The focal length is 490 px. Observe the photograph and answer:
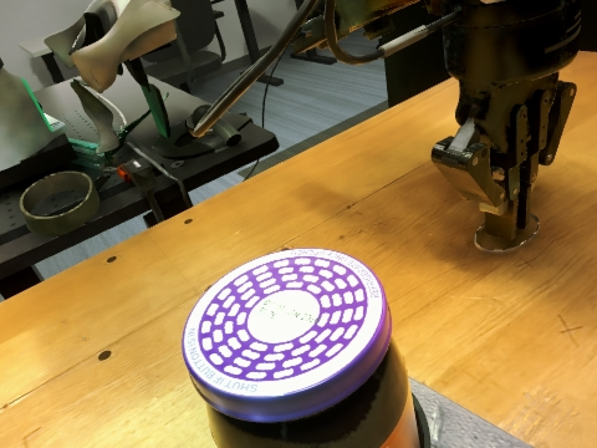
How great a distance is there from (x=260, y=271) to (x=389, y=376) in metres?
0.057

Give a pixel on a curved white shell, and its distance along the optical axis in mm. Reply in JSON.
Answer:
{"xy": [100, 49], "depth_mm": 574}

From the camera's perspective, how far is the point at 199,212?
0.515 meters

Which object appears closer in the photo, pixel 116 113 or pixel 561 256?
pixel 561 256

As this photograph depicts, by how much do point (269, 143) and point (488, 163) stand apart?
414 millimetres

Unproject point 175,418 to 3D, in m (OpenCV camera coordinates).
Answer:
(-0.074, 0.118, 0.301)

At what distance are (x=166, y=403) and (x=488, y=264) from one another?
0.238m

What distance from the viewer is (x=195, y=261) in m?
0.439

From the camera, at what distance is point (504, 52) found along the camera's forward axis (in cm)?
26.7

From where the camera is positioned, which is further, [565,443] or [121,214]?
[121,214]

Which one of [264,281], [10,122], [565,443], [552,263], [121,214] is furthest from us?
[10,122]

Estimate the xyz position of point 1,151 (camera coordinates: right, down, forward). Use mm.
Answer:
(-377, -93, 640)

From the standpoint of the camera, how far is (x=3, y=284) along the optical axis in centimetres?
96.2

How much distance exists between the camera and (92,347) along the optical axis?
37.4 centimetres

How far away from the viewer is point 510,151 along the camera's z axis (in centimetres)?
31.3

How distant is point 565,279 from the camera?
32.2cm

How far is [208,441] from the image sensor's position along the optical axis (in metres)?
0.283

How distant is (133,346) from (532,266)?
0.290 meters

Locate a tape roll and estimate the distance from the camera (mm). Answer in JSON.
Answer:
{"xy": [64, 222], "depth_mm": 569}
